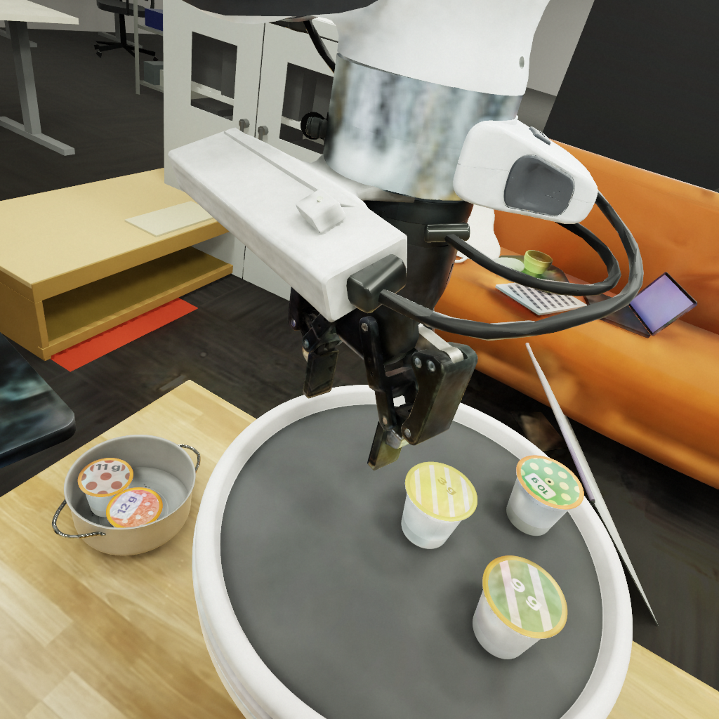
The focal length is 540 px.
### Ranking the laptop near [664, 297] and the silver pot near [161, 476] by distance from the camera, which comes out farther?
the laptop

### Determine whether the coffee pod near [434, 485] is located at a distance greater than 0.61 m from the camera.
nope

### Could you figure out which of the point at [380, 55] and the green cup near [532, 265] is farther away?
the green cup near [532, 265]

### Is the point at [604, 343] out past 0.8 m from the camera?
yep

